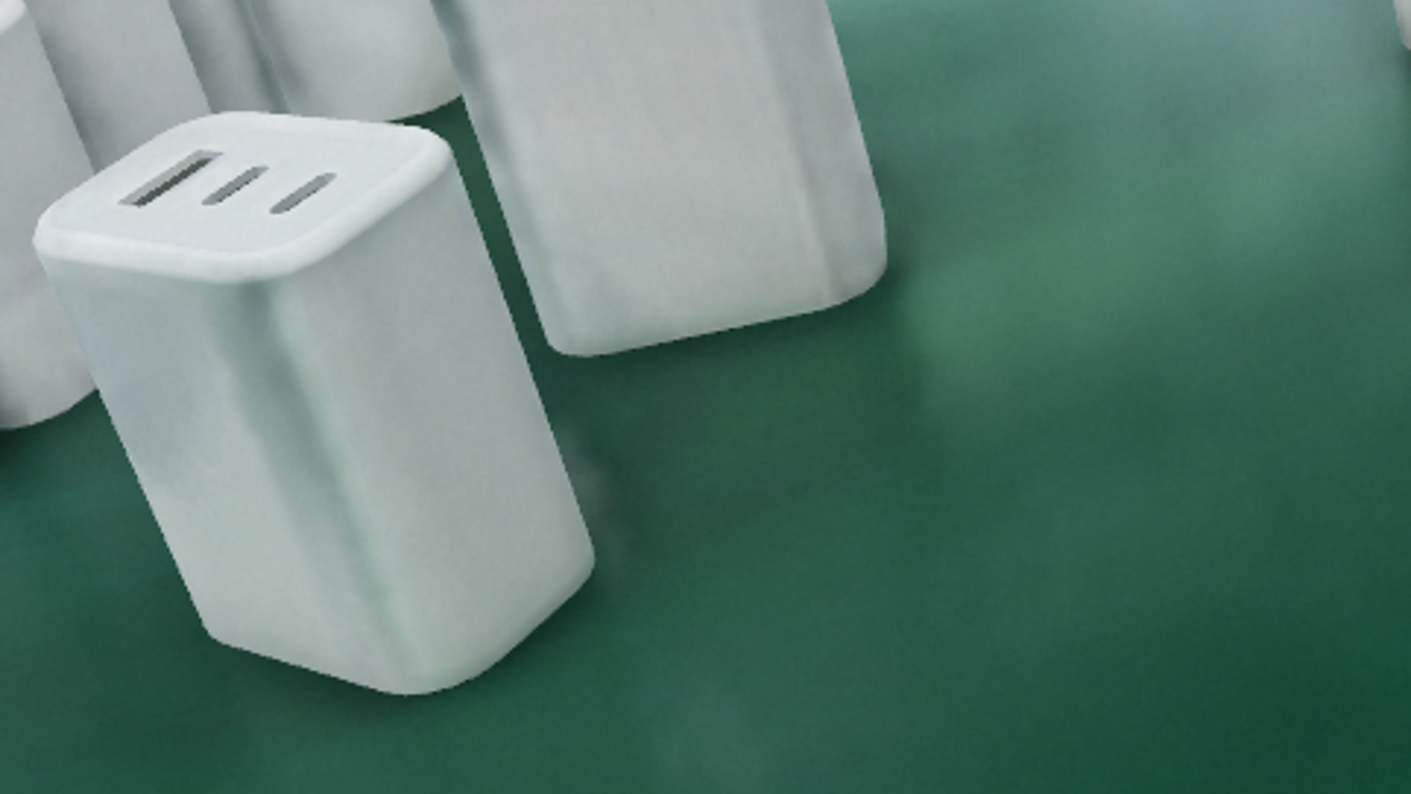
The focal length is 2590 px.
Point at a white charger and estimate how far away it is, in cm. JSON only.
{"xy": [223, 350], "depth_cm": 25.1}
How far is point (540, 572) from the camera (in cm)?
27.0
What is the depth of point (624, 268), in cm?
31.2
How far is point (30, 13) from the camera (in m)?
0.352
